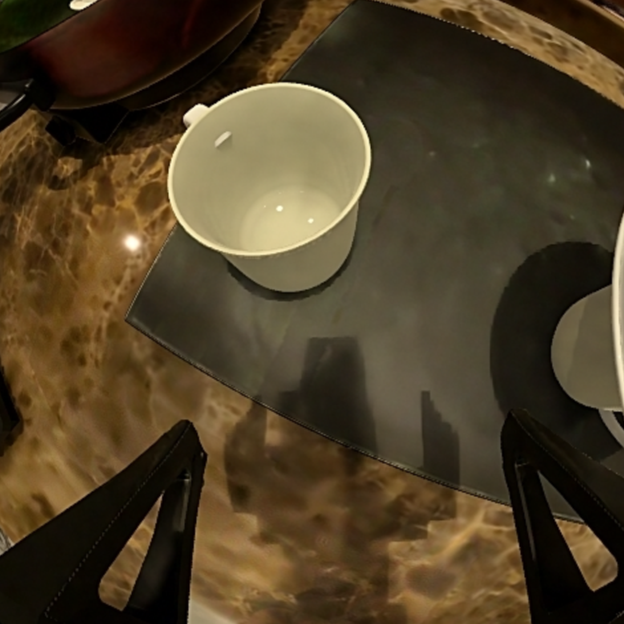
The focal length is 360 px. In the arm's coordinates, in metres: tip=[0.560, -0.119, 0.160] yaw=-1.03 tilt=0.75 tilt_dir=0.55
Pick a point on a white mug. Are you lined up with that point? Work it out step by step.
White mug: at (279, 198)
Going straight down, the gripper lands at: (349, 403)
Error right in the picture ≈ -0.043 m
Error up in the picture ≈ 0.132 m
Picture right, in the arm's axes = (cos(yaw), sin(yaw)) = (cos(-1.03), sin(-1.03)) = (0.515, -0.857)
Picture up, in the arm's axes = (-sin(yaw), cos(yaw)) = (0.857, 0.515)
Move = error right · picture right + error up · picture up = -0.043 · (0.515, -0.857) + 0.132 · (0.857, 0.515) = (0.091, 0.105) m
Target = tip + move = (0.560, -0.119) + (0.091, 0.105) = (0.651, -0.014) m
Length of the move = √(0.091² + 0.105²) = 0.139 m
Lined up (within 0.02 m)? 0.139 ≥ 0.02, so no
